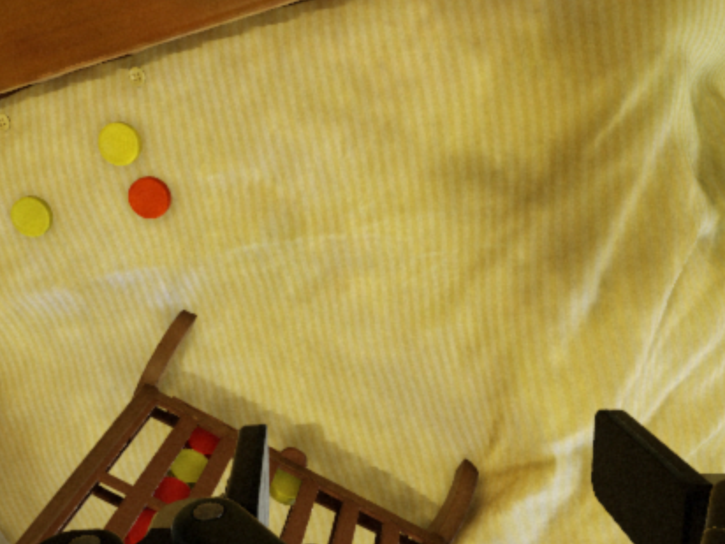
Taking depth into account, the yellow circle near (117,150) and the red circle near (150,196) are 4.1 cm apart.
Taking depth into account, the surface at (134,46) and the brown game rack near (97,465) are 26.5 cm apart.
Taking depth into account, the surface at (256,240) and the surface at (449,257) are 14.2 cm apart.
